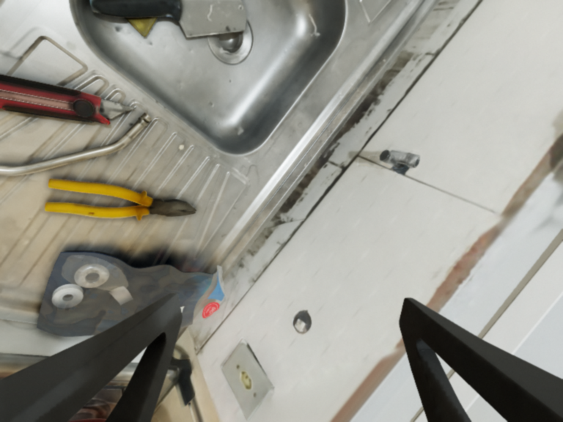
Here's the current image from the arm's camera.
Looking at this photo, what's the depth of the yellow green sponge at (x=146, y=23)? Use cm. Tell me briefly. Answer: Depth: 44.8 centimetres.
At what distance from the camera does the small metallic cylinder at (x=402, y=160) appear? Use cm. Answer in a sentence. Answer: That's 49.6 centimetres.
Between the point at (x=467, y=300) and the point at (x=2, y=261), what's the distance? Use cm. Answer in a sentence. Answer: It comes to 66.1 centimetres.
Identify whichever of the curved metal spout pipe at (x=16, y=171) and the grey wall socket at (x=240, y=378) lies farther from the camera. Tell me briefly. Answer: Probably the grey wall socket.
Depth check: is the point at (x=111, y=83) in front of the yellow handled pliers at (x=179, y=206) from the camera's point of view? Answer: yes
